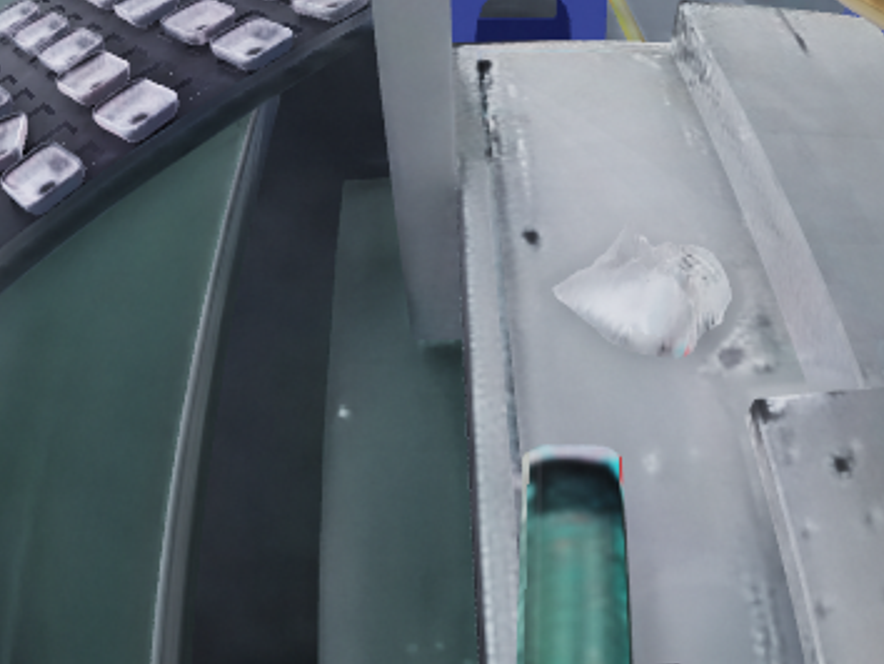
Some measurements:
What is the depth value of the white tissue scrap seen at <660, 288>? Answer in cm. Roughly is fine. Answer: Roughly 23 centimetres.
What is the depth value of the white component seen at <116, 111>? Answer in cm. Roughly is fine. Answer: Roughly 33 centimetres.
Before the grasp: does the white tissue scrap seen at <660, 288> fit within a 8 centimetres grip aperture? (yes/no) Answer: Yes.
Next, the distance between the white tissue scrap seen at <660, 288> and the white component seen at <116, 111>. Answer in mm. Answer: Roughly 290 millimetres.
